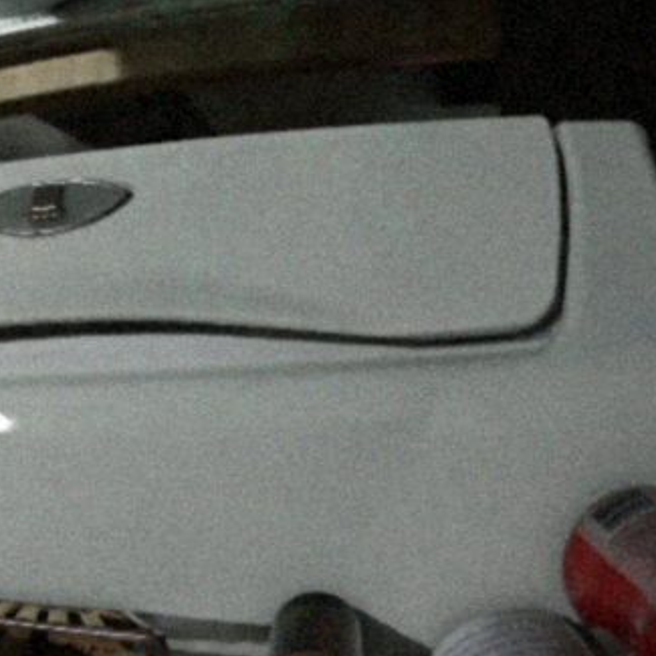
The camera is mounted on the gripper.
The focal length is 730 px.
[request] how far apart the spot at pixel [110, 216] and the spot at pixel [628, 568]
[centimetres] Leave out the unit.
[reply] 29.5
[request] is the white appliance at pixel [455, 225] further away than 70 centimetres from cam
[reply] no
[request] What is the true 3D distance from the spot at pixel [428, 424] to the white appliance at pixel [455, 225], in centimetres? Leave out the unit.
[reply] 10.2
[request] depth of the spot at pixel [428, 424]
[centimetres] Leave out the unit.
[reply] 31.8
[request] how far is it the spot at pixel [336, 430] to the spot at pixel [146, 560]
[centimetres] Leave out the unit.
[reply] 10.7
